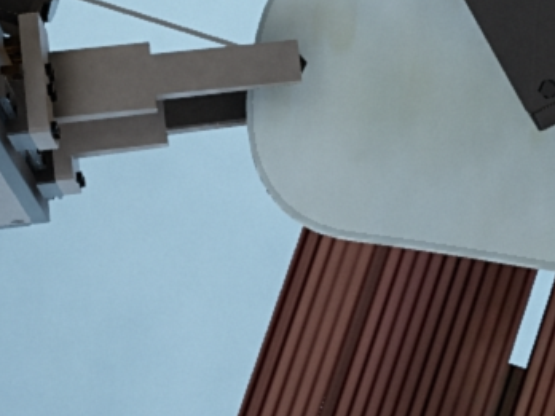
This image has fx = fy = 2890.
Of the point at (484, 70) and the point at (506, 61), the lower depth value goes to the point at (506, 61).
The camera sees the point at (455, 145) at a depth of 0.917m.
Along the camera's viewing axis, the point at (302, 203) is 0.914m out.
